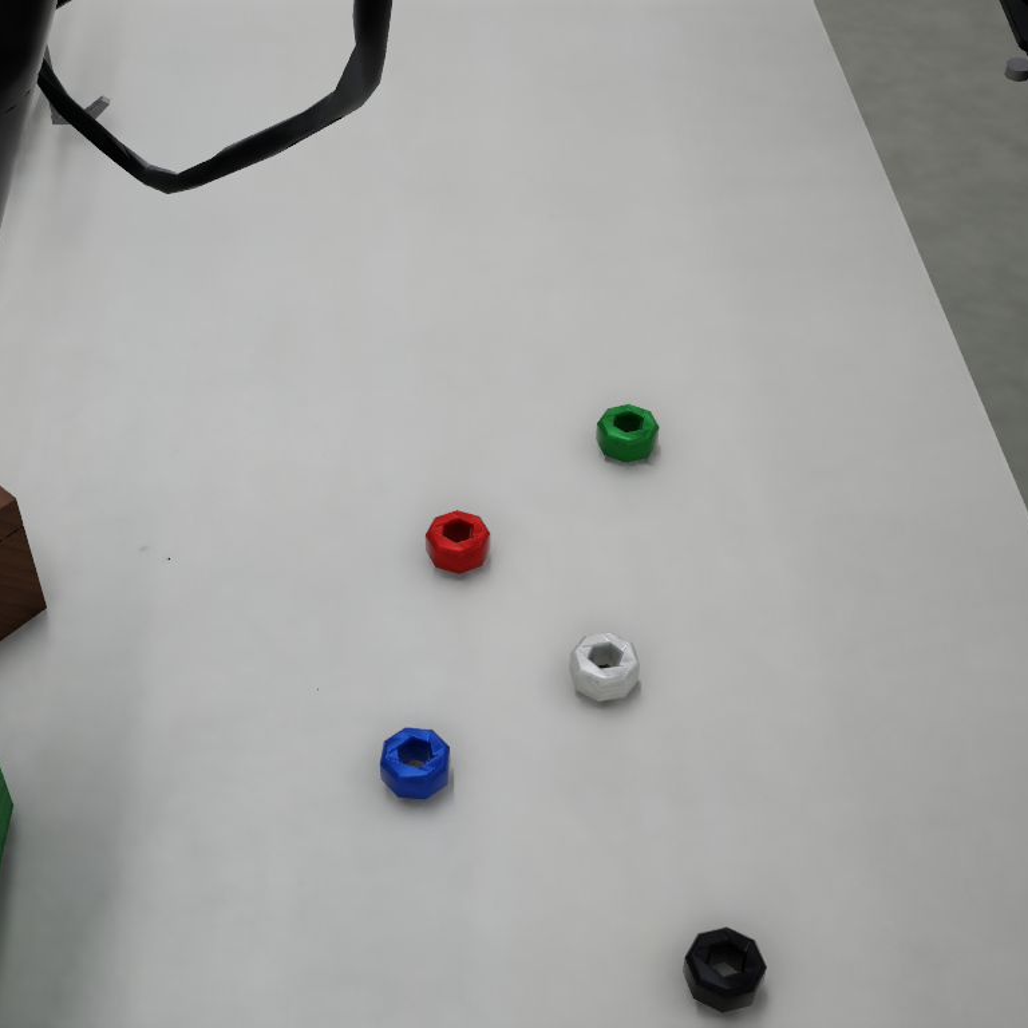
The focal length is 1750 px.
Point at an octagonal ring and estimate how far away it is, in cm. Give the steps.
Location: (608, 653)
Edges: (570, 671), (639, 661)
Span in pixels = √((639 - 570)² + (671 - 661)²) = 70 px
Actual span ≈ 1.9 cm
Distance = focal length × actual span / span in pixels = 1750 × 1.9 / 70 = 47.5 cm
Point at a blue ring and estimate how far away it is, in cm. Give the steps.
Location: (419, 747)
Edges: (412, 798), (418, 728)
Span in pixels = √((418 - 412)² + (798 - 728)²) = 70 px
Actual span ≈ 1.9 cm
Distance = focal length × actual span / span in pixels = 1750 × 1.9 / 70 = 47.5 cm
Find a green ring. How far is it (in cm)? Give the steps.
Location: (632, 438)
Edges: (597, 423), (657, 443)
Span in pixels = √((657 - 597)² + (443 - 423)²) = 63 px
Actual span ≈ 2.0 cm
Distance = focal length × actual span / span in pixels = 1750 × 2.0 / 63 = 55.6 cm
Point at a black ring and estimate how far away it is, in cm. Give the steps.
Location: (708, 979)
Edges: (688, 951), (760, 987)
Span in pixels = √((760 - 688)² + (987 - 951)²) = 80 px
Actual span ≈ 1.9 cm
Distance = focal length × actual span / span in pixels = 1750 × 1.9 / 80 = 41.6 cm
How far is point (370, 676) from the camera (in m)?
0.496
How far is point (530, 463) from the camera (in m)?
0.550
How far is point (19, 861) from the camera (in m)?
0.460
